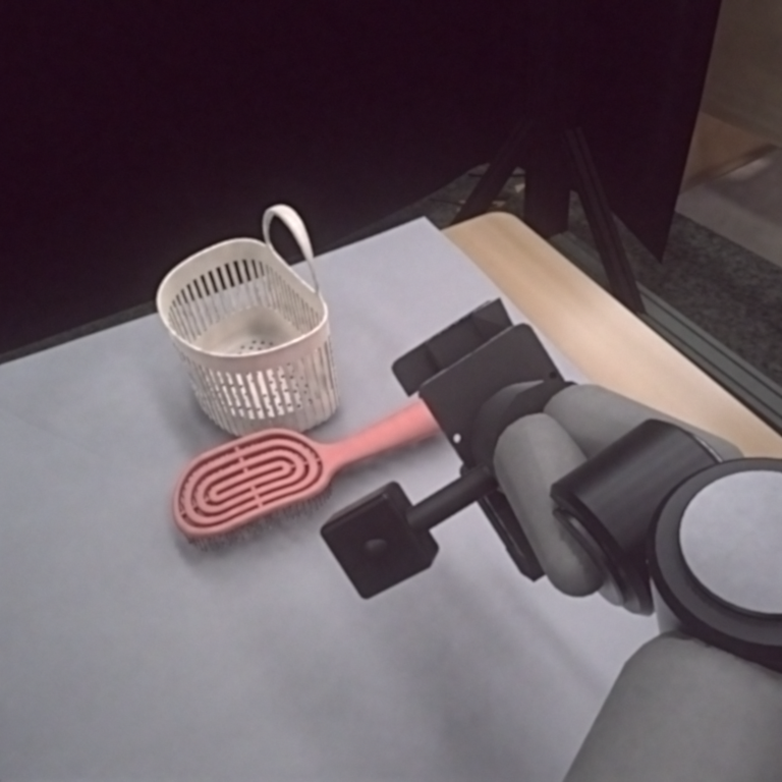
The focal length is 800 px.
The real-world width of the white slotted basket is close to 12.2 centimetres.
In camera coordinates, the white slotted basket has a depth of 59.9 centimetres.
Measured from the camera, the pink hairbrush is 57.5 centimetres away.
